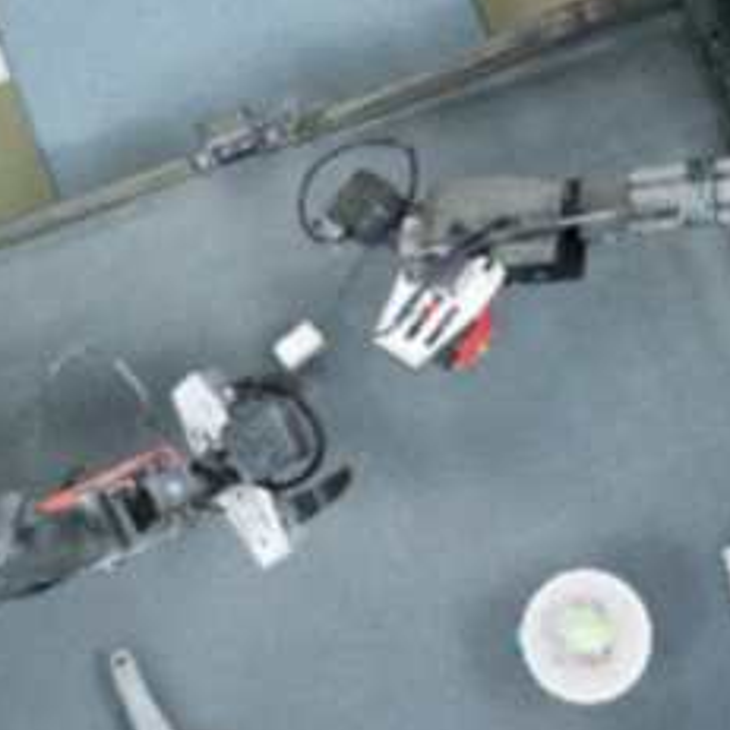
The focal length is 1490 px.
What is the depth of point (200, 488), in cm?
105.2
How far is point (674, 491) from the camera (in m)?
1.296
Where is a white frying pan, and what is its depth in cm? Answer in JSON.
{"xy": [137, 693], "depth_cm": 120.7}
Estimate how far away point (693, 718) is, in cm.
126.7
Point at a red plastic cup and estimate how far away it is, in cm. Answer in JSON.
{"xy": [579, 586], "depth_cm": 122.9}
